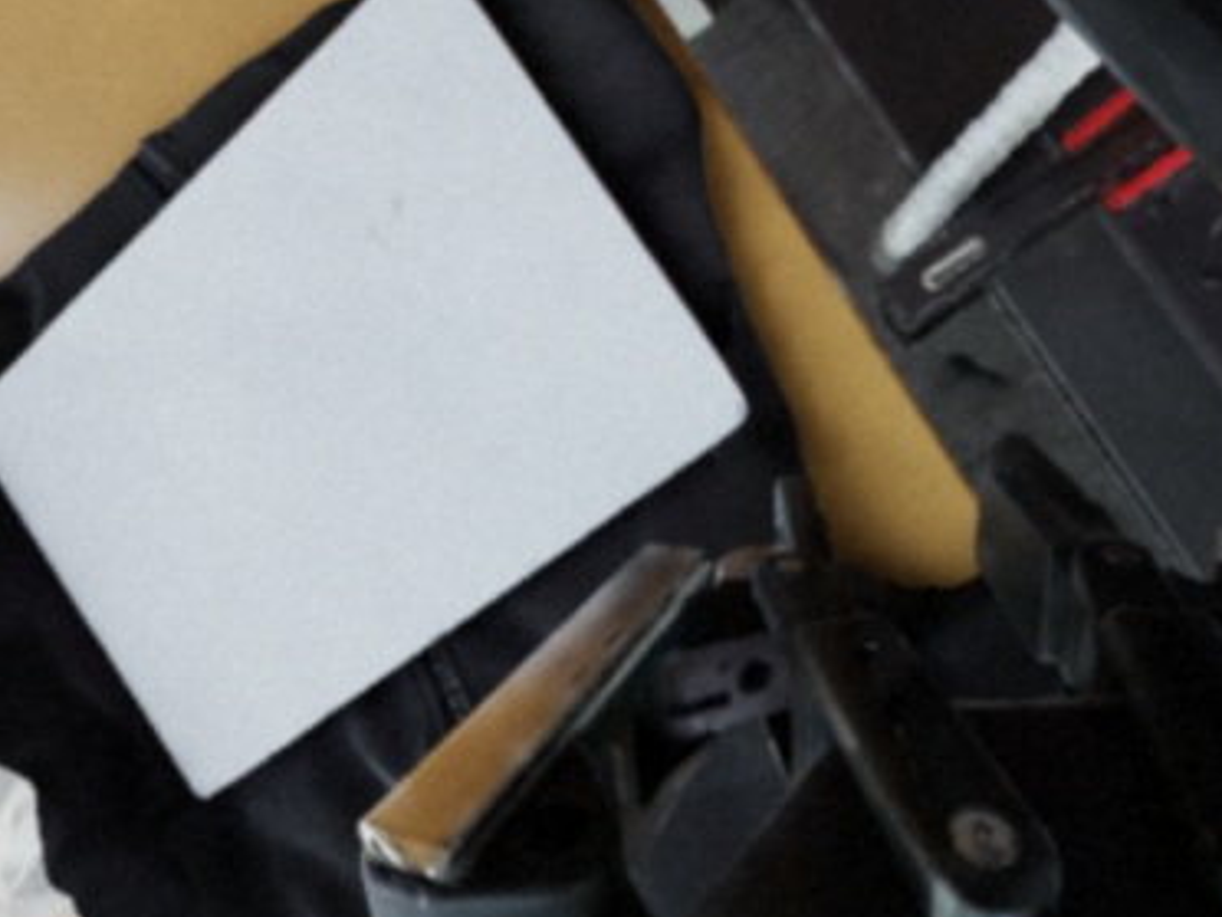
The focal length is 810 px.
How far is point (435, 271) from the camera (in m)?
0.293
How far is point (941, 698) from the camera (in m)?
0.085
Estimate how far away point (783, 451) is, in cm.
26.9
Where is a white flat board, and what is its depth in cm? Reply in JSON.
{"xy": [445, 438], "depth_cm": 30.0}
